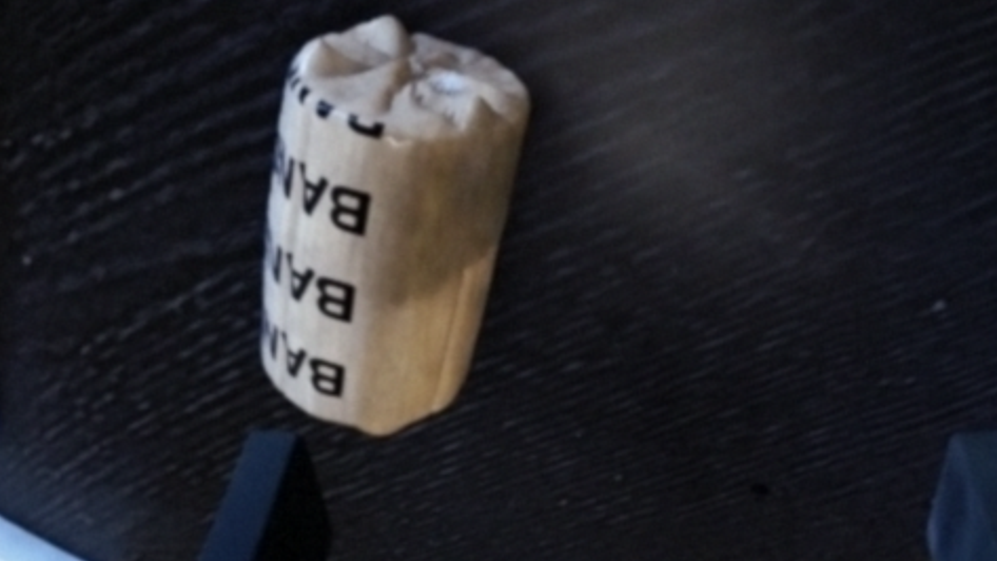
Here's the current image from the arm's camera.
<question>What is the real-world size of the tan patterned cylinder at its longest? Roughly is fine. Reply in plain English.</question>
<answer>9 centimetres, roughly.</answer>
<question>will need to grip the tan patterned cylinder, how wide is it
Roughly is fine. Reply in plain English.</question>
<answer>Close to 5 centimetres.</answer>
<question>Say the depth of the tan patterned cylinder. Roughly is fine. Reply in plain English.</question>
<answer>Around 18 centimetres.</answer>
